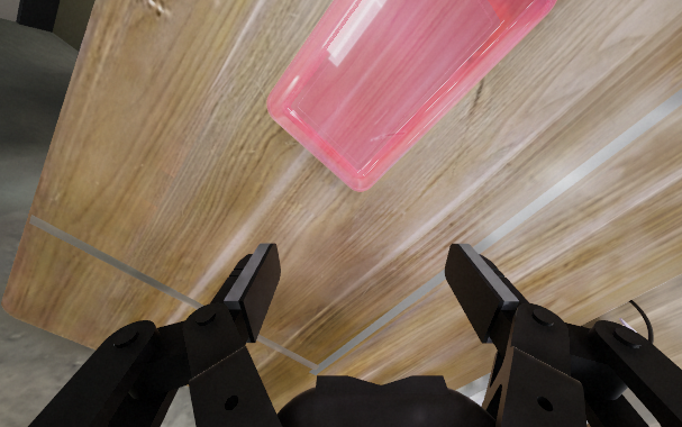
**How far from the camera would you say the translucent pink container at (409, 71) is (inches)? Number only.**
6.5

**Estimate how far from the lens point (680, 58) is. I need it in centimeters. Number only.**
20.0

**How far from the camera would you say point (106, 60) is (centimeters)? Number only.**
21.9

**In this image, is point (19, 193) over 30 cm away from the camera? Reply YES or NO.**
YES

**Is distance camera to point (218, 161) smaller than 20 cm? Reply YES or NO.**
NO

